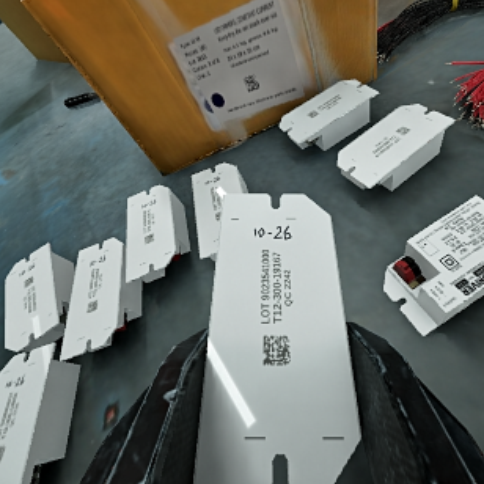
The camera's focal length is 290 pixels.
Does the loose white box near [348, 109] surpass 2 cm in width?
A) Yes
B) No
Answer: A
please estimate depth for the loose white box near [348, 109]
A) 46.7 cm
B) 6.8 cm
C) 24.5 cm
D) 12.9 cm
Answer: C
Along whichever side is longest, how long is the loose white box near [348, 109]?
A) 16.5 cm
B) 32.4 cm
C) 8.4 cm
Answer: C
